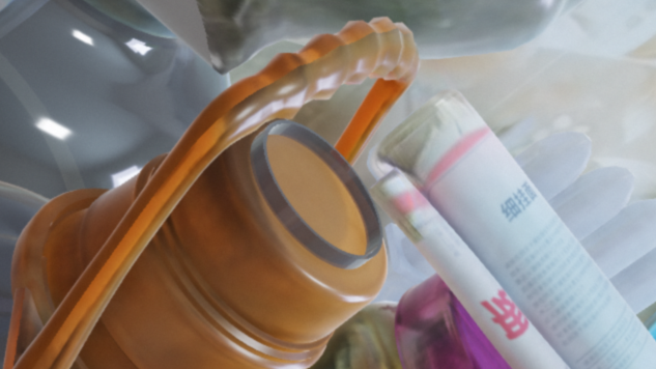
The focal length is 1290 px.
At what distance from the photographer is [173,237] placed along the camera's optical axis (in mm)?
229

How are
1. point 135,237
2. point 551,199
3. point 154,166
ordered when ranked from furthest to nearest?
1. point 551,199
2. point 154,166
3. point 135,237

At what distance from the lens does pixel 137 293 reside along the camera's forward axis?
0.757 ft

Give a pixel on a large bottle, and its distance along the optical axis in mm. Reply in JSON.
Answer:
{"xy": [53, 309], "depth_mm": 238}

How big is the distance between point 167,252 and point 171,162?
0.025m

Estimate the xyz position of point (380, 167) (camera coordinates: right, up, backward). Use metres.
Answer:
(0.025, 0.008, -0.611)

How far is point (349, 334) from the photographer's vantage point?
64.2 cm

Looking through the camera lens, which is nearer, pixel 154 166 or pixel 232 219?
pixel 232 219

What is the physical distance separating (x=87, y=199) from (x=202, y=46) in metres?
0.095

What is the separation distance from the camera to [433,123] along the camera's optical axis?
0.602 m

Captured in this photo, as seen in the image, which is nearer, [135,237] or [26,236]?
[135,237]

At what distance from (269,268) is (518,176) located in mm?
406

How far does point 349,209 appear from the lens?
25.0 cm

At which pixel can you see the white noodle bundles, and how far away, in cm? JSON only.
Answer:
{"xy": [515, 236], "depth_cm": 59.9}

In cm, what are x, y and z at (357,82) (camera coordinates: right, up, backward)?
(0.5, 1.9, -23.7)

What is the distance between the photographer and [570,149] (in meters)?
0.668

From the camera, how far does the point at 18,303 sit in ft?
0.772

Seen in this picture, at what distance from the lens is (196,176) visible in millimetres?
211
